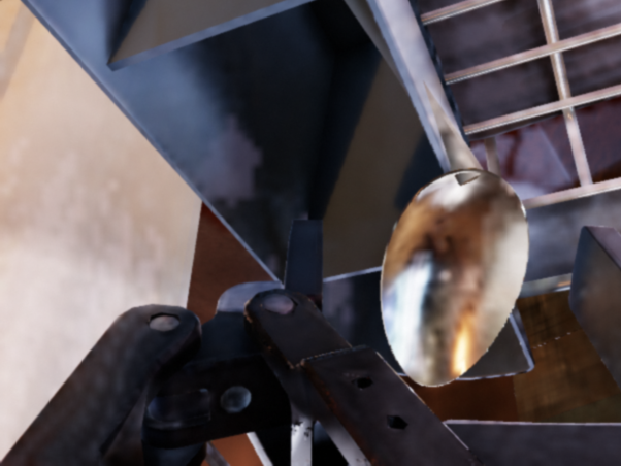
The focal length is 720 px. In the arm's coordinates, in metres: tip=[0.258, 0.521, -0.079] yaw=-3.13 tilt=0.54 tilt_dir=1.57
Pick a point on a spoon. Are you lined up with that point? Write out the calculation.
Spoon: pixel (434, 330)
Where the gripper would land: (441, 225)
Error right in the picture ≈ 0.002 m
Error up in the picture ≈ -0.028 m
Picture right, in the arm's axes = (cos(yaw), sin(yaw)) = (cos(-3.13), sin(-3.13)) = (-1.000, -0.012)
Picture up, in the arm's axes = (-sin(yaw), cos(yaw)) = (0.012, -1.000)
Move = error right × picture right + error up × picture up = 0.002 × (-1.000, -0.012) + (-0.028) × (0.012, -1.000) = (-0.002, 0.028) m
New position = tip + move = (0.258, 0.521) + (-0.002, 0.028) = (0.256, 0.549) m
Distance to move = √((-0.002)² + 0.028²) = 0.028 m
Lined up (within 0.02 m)? 0.028 ≥ 0.02, so no
